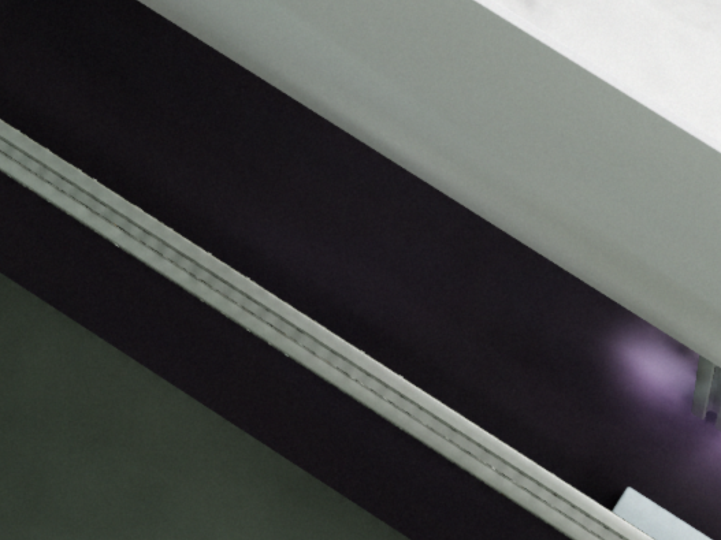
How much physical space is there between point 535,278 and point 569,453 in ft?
0.547

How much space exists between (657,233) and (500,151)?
0.441 ft

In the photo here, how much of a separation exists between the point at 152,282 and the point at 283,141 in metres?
0.183

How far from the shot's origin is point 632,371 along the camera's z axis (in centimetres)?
311.1

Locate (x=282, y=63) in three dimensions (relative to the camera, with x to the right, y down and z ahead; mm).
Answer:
(-53, -140, 2262)

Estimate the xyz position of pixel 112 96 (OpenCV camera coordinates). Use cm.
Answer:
(-23.7, -16.6, 318.3)

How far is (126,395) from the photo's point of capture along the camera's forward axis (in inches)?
124.10

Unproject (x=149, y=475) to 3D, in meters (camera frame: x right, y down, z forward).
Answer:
(-0.198, 0.193, 3.142)

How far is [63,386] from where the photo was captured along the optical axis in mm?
3158

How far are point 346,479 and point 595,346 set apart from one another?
0.865 feet

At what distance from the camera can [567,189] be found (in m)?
1.932

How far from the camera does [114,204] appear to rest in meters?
3.051

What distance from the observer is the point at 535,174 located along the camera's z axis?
6.423 feet

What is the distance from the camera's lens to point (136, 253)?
3044 mm

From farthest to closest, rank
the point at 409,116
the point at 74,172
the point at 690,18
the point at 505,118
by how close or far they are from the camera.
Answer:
the point at 74,172
the point at 690,18
the point at 409,116
the point at 505,118

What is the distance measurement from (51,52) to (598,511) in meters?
0.696

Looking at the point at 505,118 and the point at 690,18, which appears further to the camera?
the point at 690,18

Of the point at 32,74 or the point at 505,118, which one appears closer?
the point at 505,118

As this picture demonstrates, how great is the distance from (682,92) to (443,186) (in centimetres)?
18.5

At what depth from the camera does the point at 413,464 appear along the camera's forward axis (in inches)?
122.80

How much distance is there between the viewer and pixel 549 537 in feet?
10.172

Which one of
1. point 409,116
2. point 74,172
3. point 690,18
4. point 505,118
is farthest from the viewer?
point 74,172
